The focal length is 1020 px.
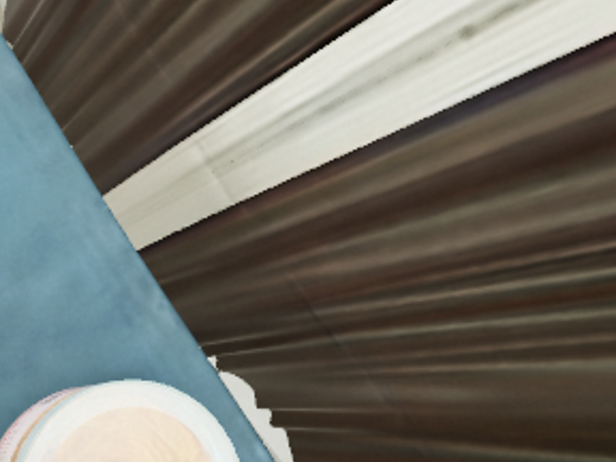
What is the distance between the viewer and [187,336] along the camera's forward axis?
43.7 centimetres

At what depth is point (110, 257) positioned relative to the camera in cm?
42.7

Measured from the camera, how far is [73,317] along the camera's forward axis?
0.415 metres

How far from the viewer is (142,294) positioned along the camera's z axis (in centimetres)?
43.1

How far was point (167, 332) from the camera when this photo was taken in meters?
0.433

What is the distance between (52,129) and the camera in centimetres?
42.4
